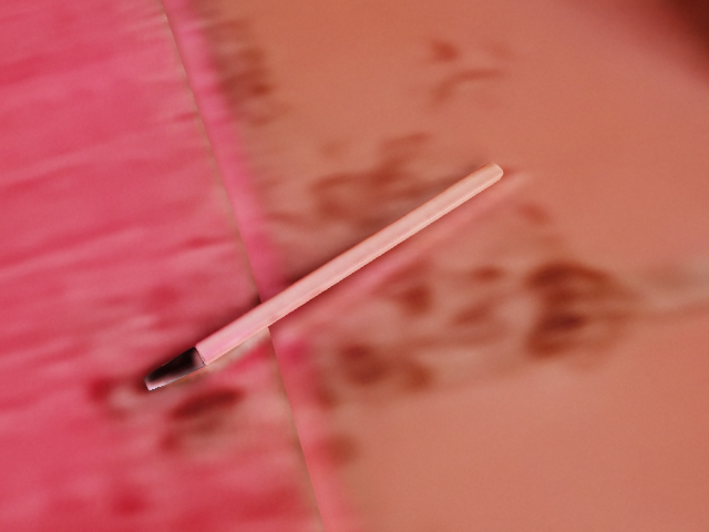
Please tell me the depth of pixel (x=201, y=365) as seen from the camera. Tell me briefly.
That's 24.5 cm.
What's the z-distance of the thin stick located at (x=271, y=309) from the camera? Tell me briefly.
I'd estimate 25.3 cm.
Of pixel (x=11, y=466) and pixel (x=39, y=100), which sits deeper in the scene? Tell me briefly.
That's pixel (x=39, y=100).
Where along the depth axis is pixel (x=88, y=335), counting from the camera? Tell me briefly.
26.0 cm, roughly.
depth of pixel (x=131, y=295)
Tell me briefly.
26.9 cm from the camera.
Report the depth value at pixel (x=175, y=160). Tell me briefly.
Maybe 30.0 cm.
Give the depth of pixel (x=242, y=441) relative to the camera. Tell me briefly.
The depth is 23.6 cm.
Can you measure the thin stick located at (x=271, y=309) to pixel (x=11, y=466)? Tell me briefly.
They're about 9.9 cm apart.
